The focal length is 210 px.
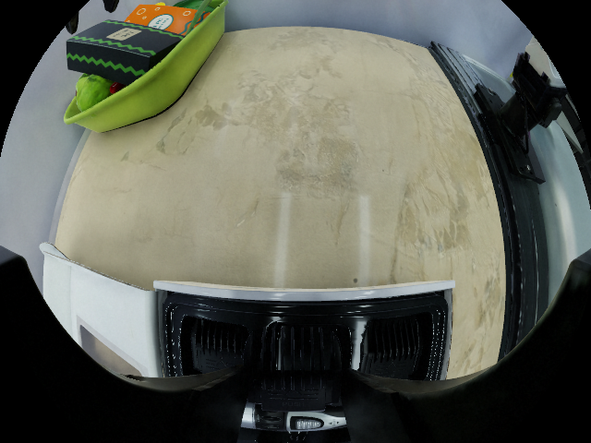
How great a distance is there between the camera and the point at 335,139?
0.694 feet

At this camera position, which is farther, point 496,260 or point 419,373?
point 496,260

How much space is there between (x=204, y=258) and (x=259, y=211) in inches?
2.71

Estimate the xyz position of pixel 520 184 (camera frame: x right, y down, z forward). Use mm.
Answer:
(365, -61, 191)

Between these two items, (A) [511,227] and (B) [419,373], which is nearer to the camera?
(B) [419,373]

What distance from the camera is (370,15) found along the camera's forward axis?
284 mm

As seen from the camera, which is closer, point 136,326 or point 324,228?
point 136,326

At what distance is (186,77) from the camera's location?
22.8cm

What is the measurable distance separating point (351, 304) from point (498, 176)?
32.5 centimetres

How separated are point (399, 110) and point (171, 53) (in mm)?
301

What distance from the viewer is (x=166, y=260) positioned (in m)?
0.181

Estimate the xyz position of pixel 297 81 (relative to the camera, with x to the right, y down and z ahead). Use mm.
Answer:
(3, -191, 240)

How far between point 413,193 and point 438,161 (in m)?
0.067

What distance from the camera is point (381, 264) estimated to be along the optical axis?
17.6cm

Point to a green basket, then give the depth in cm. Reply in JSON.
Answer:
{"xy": [169, 86], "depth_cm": 20.2}

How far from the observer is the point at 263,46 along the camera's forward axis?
0.897 ft

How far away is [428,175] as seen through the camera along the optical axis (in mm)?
199

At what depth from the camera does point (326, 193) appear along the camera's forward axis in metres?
0.195

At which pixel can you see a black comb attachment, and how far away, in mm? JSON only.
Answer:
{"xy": [294, 389], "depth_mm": 80}
